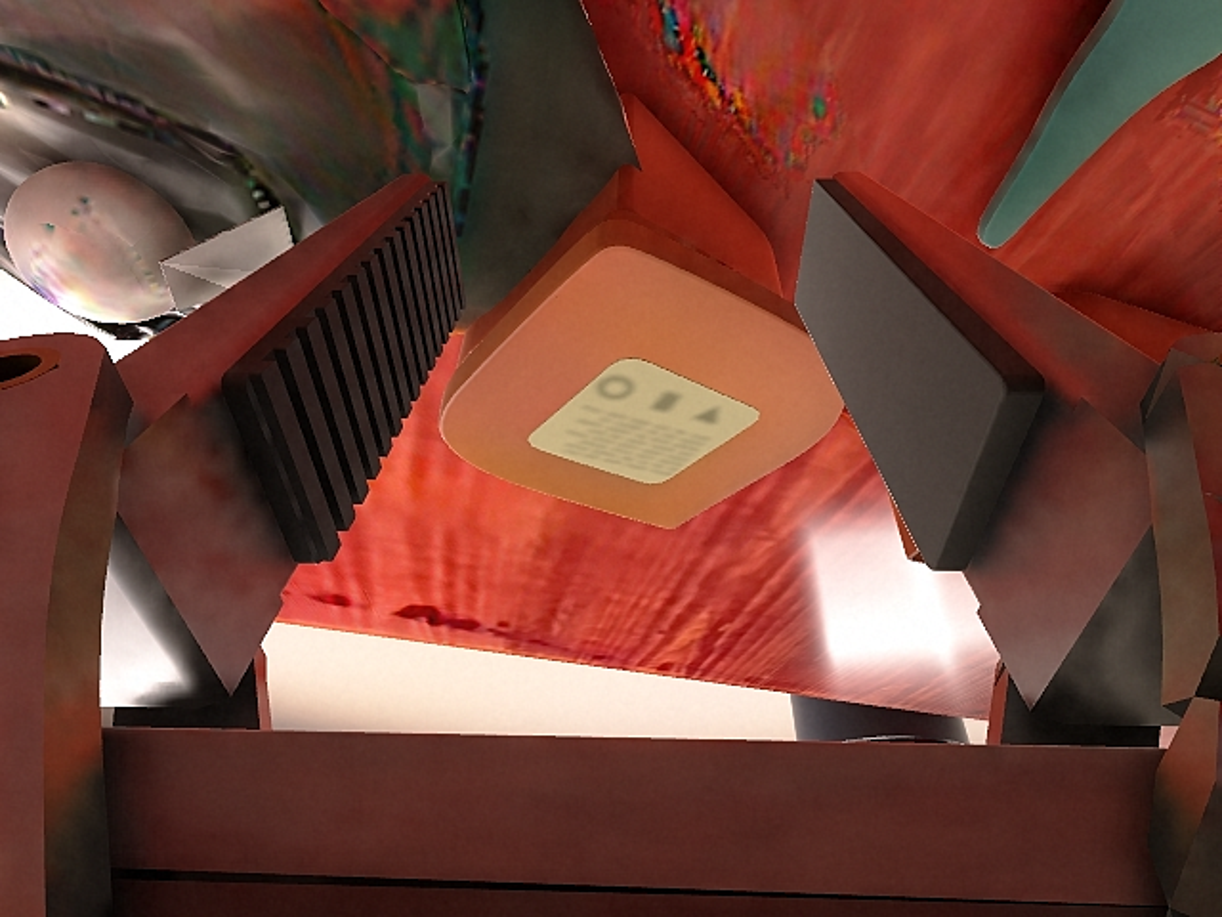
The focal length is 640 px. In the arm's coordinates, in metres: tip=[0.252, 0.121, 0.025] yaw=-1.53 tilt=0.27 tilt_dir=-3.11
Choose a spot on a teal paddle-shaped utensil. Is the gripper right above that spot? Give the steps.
Teal paddle-shaped utensil: pixel (1129, 44)
Where the gripper would land: (632, 14)
Gap right in the picture ~ 0.121 m
Gap up in the picture ~ -0.003 m
Picture right, in the arm's axes = (cos(yaw), sin(yaw)) = (cos(-1.53), sin(-1.53)) = (0.041, -0.999)
Picture up, in the arm's axes = (-sin(yaw), cos(yaw)) = (0.999, 0.041)
Move = gap right * picture right + gap up * picture up = 0.121 * (0.041, -0.999) + (-0.003) * (0.999, 0.041) = (0.002, -0.121) m
Target = tip + move = (0.252, 0.121) + (0.002, -0.121) = (0.254, 0.000) m
Length of the move = sqrt(0.002**2 + (-0.121)**2) = 0.121 m
Lined up (within 0.02 m)? 0.121 >= 0.02, so no
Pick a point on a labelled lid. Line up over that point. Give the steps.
Labelled lid: pixel (596, 421)
Where the gripper would land: (632, 14)
Gap right in the picture ~ -0.010 m
Gap up in the picture ~ -0.072 m
Picture right, in the arm's axes = (cos(yaw), sin(yaw)) = (cos(-1.53), sin(-1.53)) = (0.041, -0.999)
Picture up, in the arm's axes = (-sin(yaw), cos(yaw)) = (0.999, 0.041)
Move = gap right * picture right + gap up * picture up = -0.010 * (0.041, -0.999) + (-0.072) * (0.999, 0.041) = (-0.072, 0.007) m
Target = tip + move = (0.252, 0.121) + (-0.072, 0.007) = (0.180, 0.128) m
Length of the move = sqrt((-0.072)**2 + 0.007**2) = 0.072 m
Lined up to begin with (within 0.02 m)? 0.072 >= 0.02, so no
